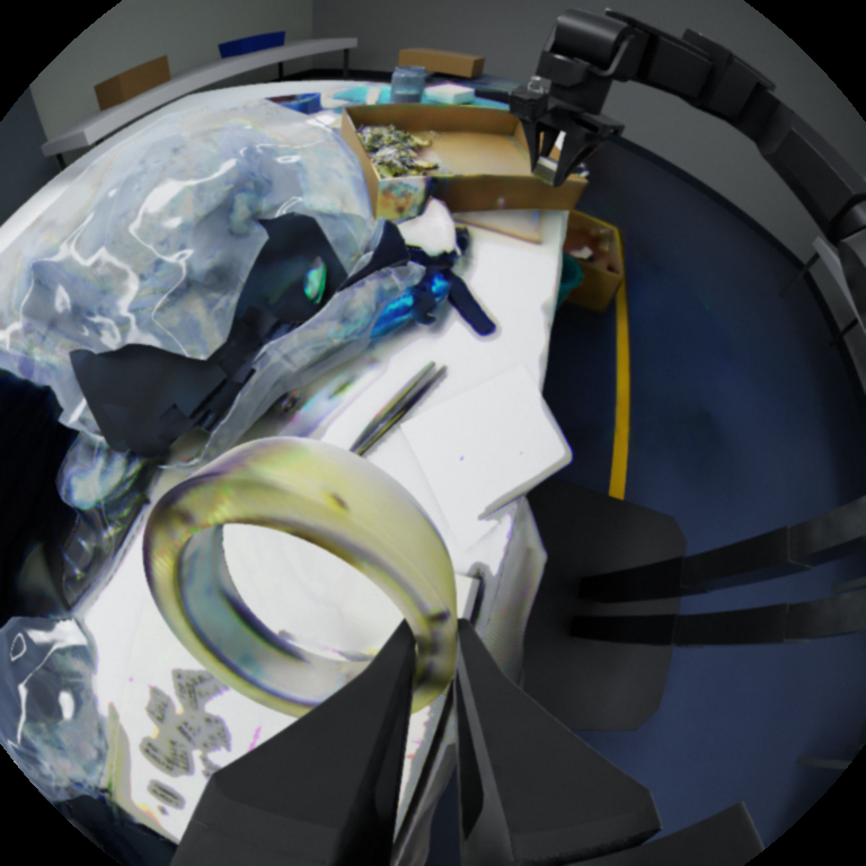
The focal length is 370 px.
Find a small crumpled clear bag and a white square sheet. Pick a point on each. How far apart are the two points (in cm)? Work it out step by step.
Small crumpled clear bag: at (81, 646), depth ≈ 16.5 cm
White square sheet: at (487, 425), depth ≈ 30.3 cm
Difference in the image plane ≈ 38.3 cm
Depth difference = 30.3 − 16.5 = 13.8 cm
Straight-line distance = √(difference in the image plane² + depth difference²) = √(38.3² + 13.8²) = 40.7 cm
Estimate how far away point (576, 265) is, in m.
1.293
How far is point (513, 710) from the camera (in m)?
0.049
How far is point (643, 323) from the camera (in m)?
1.581
